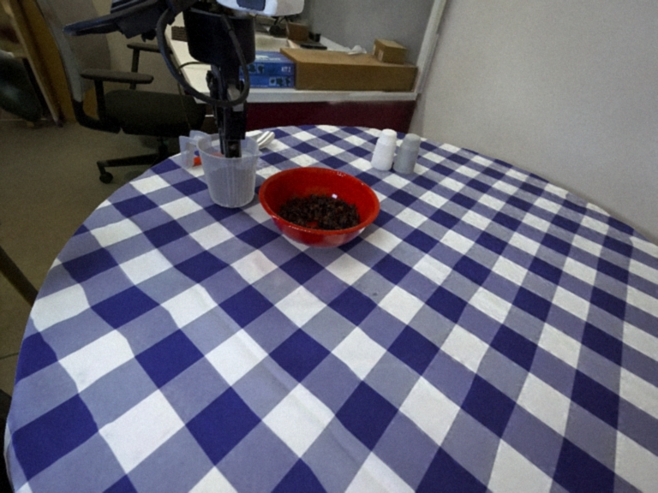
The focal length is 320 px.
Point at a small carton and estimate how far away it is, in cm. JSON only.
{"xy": [397, 50], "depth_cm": 109.4}
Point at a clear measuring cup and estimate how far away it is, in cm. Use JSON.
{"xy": [236, 186], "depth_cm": 44.4}
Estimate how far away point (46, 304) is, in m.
0.31
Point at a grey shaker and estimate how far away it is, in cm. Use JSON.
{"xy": [403, 167], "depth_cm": 62.5}
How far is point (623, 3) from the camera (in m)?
0.64
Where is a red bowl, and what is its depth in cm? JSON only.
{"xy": [307, 182], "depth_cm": 49.0}
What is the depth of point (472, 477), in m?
0.25
